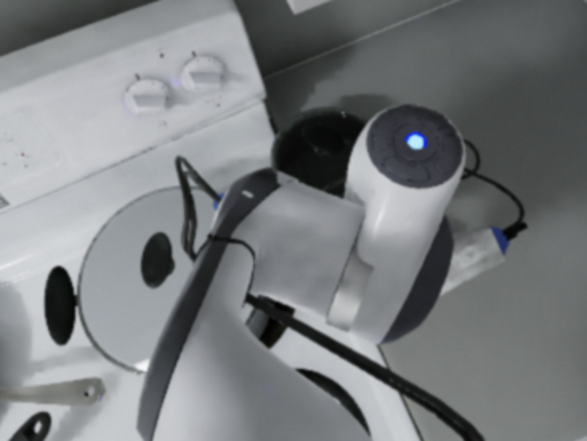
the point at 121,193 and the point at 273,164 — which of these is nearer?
the point at 273,164

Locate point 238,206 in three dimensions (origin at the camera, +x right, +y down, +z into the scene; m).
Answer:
(-0.041, -0.012, 0.410)

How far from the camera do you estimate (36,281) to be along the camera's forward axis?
0.82 m

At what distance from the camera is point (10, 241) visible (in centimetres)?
80.5

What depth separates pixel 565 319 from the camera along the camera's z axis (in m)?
0.71

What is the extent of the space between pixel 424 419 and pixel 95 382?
0.38 m

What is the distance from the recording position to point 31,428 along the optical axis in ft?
2.19

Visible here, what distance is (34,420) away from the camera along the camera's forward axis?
2.177ft

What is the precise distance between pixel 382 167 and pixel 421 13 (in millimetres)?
637

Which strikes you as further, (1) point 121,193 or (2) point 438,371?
(1) point 121,193

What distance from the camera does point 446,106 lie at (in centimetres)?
84.6

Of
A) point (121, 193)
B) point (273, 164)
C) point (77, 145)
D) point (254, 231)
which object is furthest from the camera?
point (121, 193)

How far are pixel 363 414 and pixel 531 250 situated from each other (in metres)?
0.30

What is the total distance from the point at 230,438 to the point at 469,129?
698 mm

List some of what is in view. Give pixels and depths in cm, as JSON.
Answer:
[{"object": "stove knob", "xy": [140, 97], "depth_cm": 64.3}]

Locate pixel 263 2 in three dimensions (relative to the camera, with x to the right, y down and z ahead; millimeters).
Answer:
(-42, -312, 762)

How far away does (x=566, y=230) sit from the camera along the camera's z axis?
752 millimetres

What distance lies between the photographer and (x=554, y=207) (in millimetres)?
765
